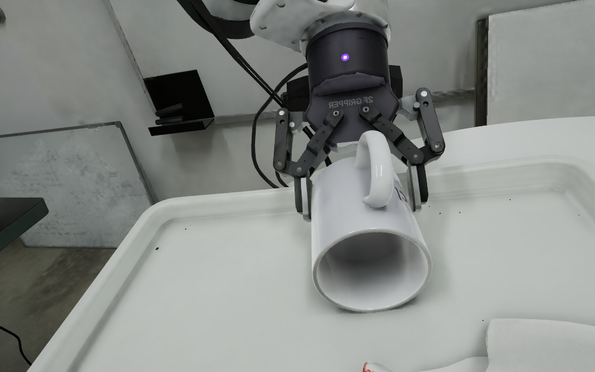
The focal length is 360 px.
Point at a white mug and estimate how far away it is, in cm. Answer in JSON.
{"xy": [370, 224], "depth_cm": 22.9}
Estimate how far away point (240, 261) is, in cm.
34.8
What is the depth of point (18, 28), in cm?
117.9
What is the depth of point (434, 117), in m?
0.301
